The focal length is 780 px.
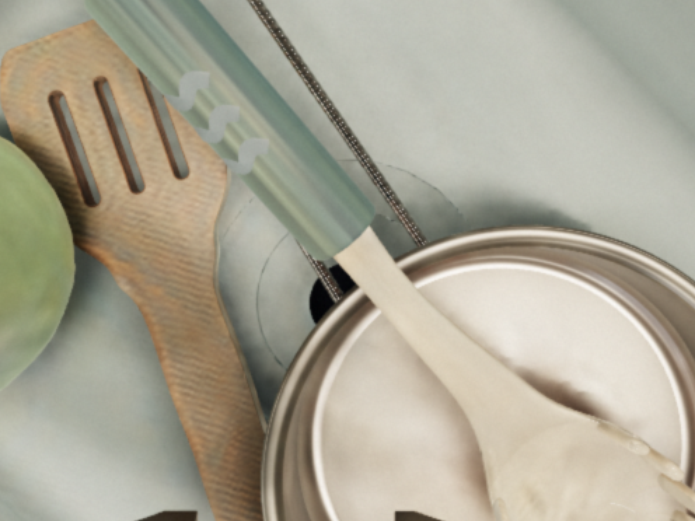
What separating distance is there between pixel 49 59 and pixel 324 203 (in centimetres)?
7.3

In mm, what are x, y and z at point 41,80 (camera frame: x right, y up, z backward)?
(-64, 38, -161)

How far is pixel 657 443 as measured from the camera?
0.174m

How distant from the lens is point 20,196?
137 mm

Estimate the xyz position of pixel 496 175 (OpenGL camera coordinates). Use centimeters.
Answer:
(3.2, 1.9, -17.1)

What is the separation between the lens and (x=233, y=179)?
0.560 feet

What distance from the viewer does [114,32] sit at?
0.122 meters

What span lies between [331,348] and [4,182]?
76mm

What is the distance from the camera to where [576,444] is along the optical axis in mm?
162

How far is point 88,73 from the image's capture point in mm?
161

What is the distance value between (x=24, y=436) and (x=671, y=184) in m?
0.155

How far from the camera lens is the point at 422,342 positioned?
0.471 feet

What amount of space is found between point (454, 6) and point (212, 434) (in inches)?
4.18

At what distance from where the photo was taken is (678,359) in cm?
17.2

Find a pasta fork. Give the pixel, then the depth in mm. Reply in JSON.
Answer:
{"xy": [631, 499], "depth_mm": 168}
